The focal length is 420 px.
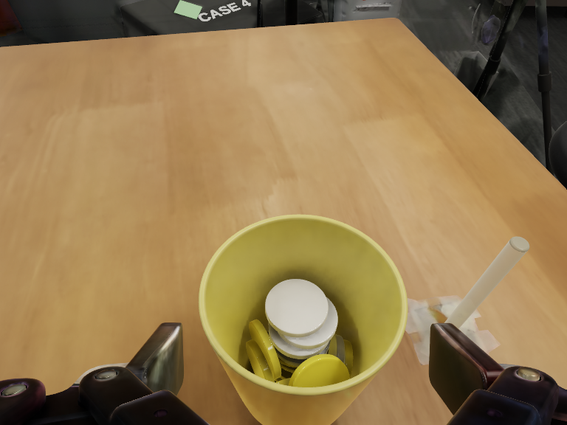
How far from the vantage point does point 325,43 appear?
488mm

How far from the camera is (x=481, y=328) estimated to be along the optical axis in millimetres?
241

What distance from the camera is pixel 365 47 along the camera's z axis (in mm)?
482

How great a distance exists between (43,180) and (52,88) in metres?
0.138

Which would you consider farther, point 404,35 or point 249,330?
point 404,35

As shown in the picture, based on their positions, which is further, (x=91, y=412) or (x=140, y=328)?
(x=140, y=328)

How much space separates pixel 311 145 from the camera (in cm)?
35.5

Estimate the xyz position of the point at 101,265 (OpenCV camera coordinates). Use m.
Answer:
(-0.114, 0.034, 0.266)

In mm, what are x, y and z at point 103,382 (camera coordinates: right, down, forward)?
(-41, 39, 97)

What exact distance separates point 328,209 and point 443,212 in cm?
8.2

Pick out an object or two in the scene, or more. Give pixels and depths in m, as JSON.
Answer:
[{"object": "white disc", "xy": [322, 336], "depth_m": 0.184}, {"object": "whitish rod", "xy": [461, 314], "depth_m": 0.217}, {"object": "yellow disc", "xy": [255, 350], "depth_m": 0.196}]

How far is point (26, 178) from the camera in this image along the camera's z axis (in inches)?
12.65

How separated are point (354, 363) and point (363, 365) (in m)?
0.017

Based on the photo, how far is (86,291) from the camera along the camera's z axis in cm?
25.4

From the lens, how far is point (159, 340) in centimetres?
12.7

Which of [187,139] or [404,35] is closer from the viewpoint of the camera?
[187,139]

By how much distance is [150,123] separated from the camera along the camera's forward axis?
373mm

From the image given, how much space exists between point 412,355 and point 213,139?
0.229 m
